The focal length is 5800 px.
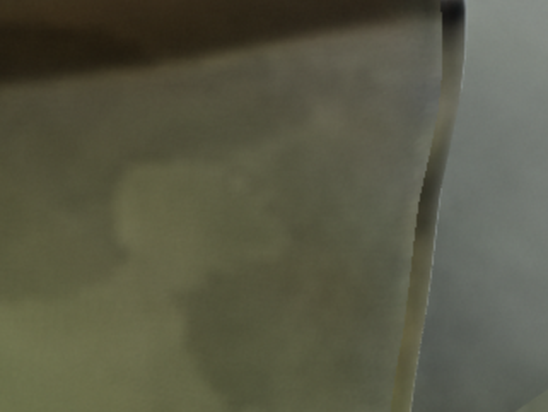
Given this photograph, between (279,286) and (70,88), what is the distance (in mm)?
37

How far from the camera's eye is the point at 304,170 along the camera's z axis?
57.2 cm

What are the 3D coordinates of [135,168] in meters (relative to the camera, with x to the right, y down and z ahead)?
(-0.013, -0.004, 0.565)

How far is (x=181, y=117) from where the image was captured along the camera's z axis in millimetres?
563

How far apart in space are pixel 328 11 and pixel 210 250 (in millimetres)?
30

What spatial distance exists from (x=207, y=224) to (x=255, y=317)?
0.047ft

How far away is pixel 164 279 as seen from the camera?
1.887 feet

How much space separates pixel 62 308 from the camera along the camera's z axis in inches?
22.60

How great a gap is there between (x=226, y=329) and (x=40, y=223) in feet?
0.086

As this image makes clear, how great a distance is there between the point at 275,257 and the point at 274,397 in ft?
0.062

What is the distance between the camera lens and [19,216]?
1.852ft

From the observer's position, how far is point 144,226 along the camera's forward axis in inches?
22.45

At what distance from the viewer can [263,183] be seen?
0.571 m

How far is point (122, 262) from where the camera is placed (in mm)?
572

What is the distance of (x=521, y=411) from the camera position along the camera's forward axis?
64.9 centimetres

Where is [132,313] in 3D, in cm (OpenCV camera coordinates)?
(-1.4, 1.1, 57.7)

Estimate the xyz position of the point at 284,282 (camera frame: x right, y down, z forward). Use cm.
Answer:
(0.1, 0.8, 58.0)
